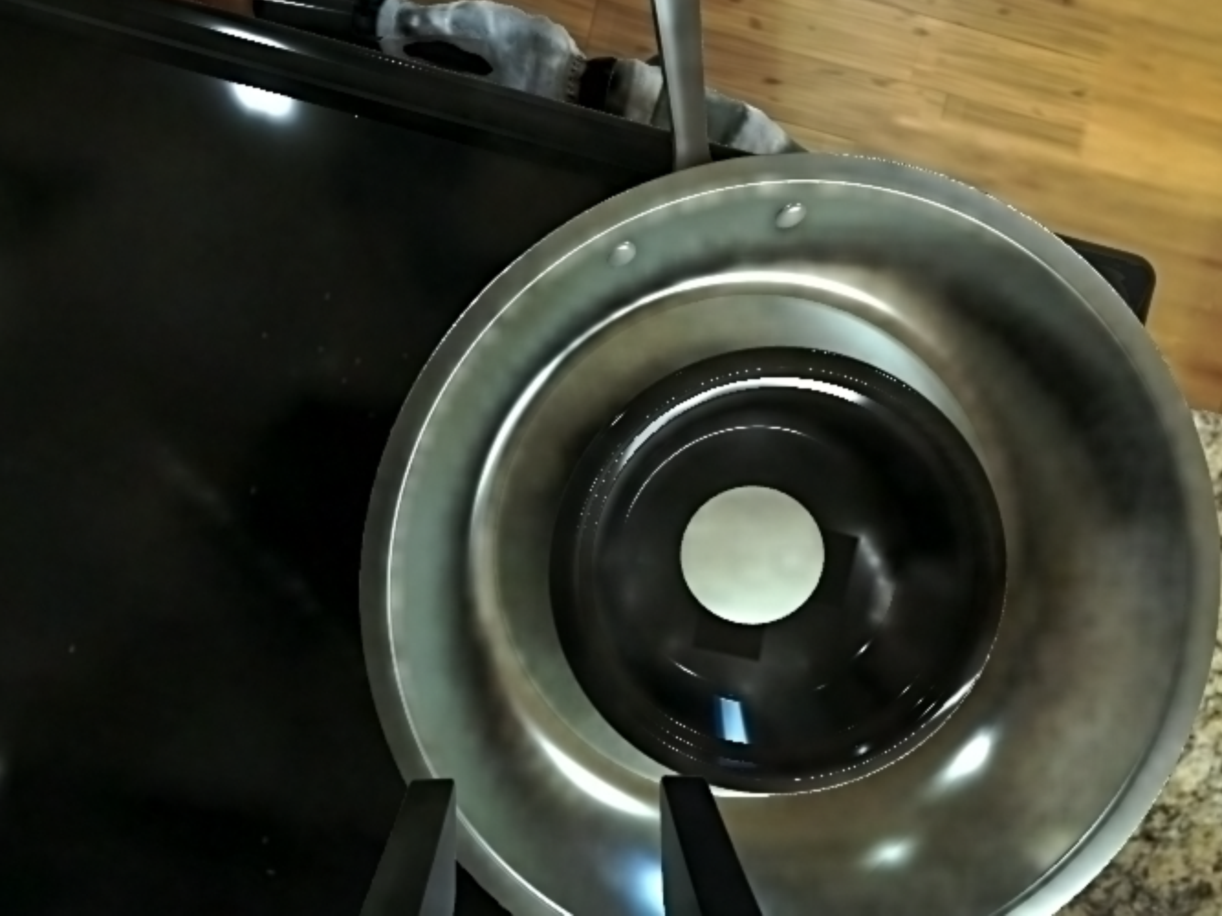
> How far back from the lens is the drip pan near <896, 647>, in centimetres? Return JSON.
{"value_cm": 23.2}
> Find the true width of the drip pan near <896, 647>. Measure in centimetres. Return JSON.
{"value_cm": 18.4}
